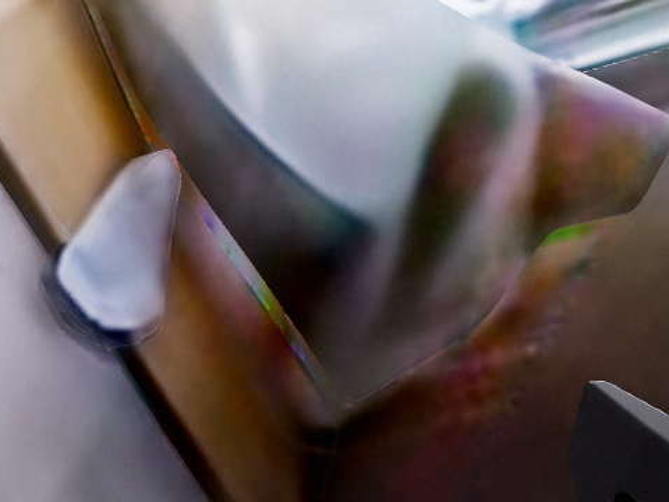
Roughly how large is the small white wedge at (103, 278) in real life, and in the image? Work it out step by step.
Actual size ≈ 14.7 cm
Opposite edges: (94, 341), (118, 174)
Size in the image = √((118 − 94)² + (341 − 174)²) = 169 px
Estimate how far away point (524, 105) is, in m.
0.699
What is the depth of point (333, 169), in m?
0.758
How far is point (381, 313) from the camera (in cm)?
84.6
